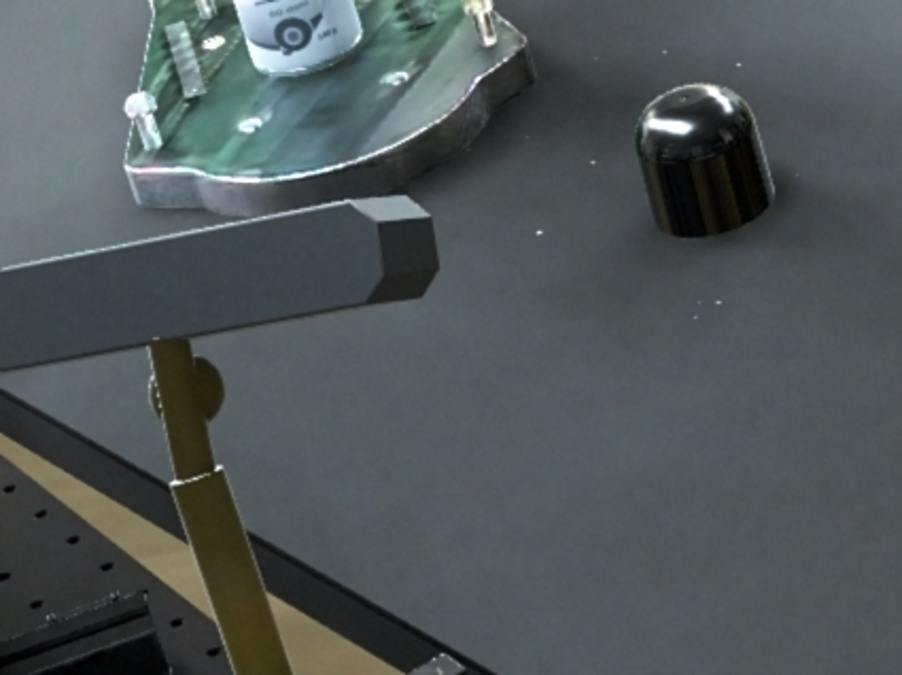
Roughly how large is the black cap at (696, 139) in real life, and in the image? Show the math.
Real size ≈ 6.3 cm
Edge pixels: (683, 87), (720, 233)
Apparent size = √((720 - 683)² + (233 - 87)²) = 151 px
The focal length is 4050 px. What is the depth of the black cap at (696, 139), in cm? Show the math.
Distance = focal length · real size / apparent size = 4050 · 6.3 / 151 = 169.0 cm
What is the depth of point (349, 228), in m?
1.137
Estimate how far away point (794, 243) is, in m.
1.669
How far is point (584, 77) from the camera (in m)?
1.854
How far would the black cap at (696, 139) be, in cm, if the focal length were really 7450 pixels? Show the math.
Distance = focal length · real size / apparent size = 7450 · 6.3 / 151 = 310.8 cm
